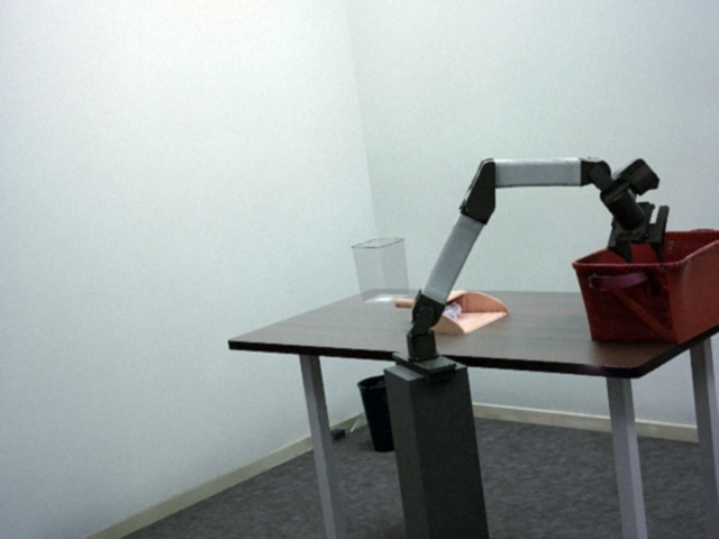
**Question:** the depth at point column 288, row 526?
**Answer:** Approximately 12.8 ft

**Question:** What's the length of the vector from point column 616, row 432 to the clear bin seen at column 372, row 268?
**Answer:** Approximately 3.2 ft

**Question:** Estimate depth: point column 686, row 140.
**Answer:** Approximately 12.9 ft

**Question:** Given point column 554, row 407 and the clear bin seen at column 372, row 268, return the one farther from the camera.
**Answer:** Point column 554, row 407

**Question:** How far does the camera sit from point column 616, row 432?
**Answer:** Approximately 8.9 ft

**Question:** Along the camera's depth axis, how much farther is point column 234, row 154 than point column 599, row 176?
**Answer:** Approximately 5.7 ft

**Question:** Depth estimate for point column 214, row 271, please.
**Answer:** Approximately 14.1 ft

